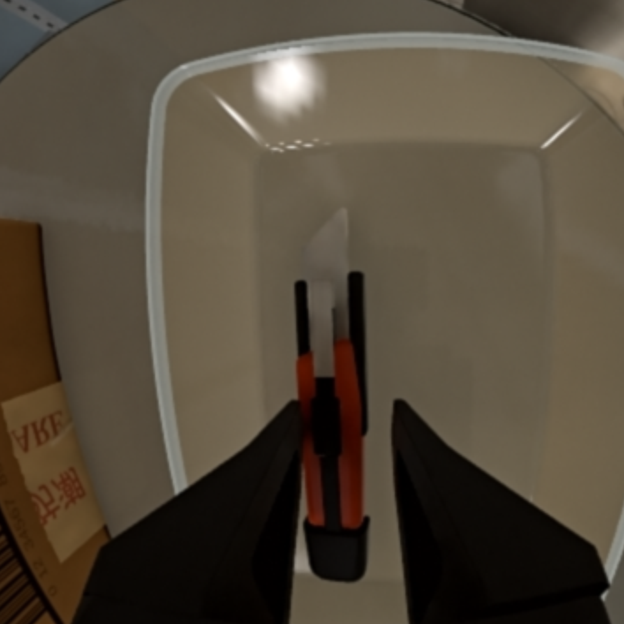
my fingertips and pixel [4, 353]: how far apart (centimetres)? Answer in a sentence. Right now, pixel [4, 353] is 13.2 cm from the gripper tips.
